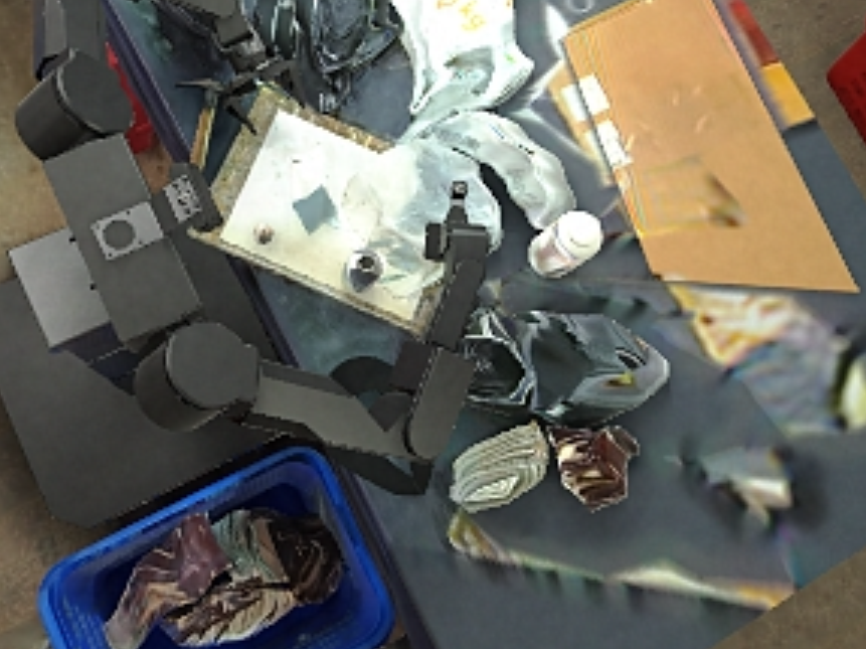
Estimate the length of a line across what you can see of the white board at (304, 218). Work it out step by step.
True size ≈ 28.6 cm
Edge pixels: (284, 268), (340, 137)
Apparent size = √((340 − 284)² + (268 − 137)²) = 142 px
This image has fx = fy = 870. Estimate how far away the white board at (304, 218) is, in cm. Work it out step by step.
Distance from the camera = focal length × true size / apparent size = 870 × 28.6 / 142 = 175.2 cm
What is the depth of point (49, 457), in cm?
197.5
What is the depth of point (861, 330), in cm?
182.0
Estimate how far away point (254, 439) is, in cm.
205.5
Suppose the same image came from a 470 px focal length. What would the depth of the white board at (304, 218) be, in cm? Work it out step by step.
Distance from the camera = focal length × true size / apparent size = 470 × 28.6 / 142 = 94.7 cm
